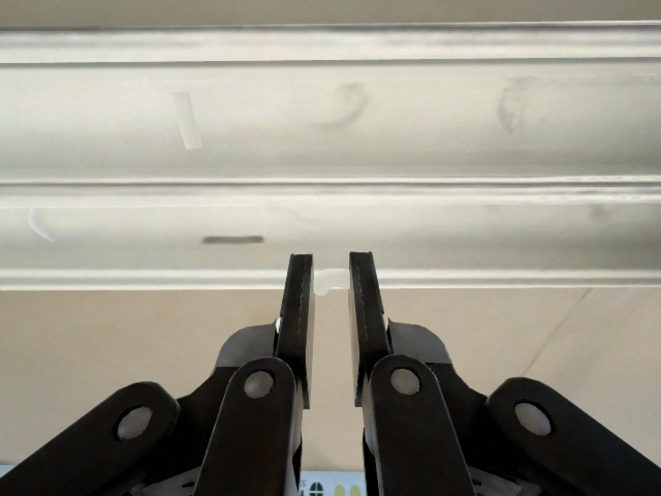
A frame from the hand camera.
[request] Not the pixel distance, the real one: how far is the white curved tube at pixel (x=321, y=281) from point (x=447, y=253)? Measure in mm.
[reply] 78 millimeters.
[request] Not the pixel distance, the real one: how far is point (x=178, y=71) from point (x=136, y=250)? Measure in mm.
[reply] 87 millimeters.
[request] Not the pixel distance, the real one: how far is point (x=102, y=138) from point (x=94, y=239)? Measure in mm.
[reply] 54 millimeters.
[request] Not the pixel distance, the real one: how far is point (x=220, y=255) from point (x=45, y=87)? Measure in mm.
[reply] 87 millimeters.
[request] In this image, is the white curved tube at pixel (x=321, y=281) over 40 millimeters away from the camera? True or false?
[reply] True.
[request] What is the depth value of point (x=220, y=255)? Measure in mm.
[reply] 136 millimeters.
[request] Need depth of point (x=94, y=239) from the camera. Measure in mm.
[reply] 138 millimeters.
